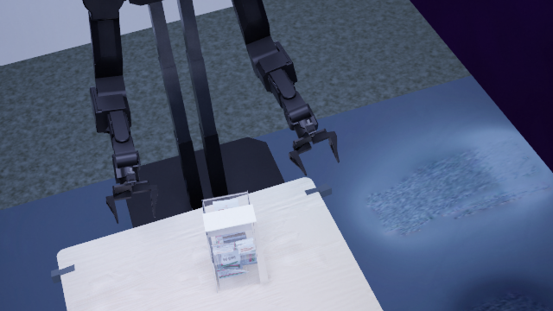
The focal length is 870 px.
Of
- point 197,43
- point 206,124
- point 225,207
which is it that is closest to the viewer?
point 225,207

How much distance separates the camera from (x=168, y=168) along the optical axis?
349.6 centimetres

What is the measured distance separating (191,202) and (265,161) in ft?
1.244

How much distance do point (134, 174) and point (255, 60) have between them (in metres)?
0.606

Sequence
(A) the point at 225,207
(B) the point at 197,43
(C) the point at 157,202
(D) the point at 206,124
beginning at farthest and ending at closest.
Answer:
(C) the point at 157,202 > (D) the point at 206,124 > (B) the point at 197,43 > (A) the point at 225,207

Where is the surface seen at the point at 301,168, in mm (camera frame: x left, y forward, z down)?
(-73, 2509, 36)

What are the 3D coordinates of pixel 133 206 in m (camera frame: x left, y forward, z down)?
(0.551, 3.353, 0.195)

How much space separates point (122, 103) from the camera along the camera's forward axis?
103.35 inches

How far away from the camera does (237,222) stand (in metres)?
2.245

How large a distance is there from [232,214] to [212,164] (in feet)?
3.019

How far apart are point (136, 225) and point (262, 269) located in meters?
1.027

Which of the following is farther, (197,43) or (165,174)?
(165,174)

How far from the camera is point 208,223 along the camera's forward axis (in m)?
2.251

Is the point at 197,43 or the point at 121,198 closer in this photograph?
the point at 121,198

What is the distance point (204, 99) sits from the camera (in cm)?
297.5

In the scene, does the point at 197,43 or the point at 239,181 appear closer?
the point at 197,43

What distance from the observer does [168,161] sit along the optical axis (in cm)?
352.3

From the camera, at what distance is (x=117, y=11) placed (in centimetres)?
250.6

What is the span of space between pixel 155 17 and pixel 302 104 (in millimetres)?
562

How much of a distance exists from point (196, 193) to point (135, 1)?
0.937 m

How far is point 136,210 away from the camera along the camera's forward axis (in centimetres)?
333.4

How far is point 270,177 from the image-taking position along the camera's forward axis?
134.00 inches

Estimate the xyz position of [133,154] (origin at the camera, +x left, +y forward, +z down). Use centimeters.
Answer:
(40.5, 246.4, -0.4)
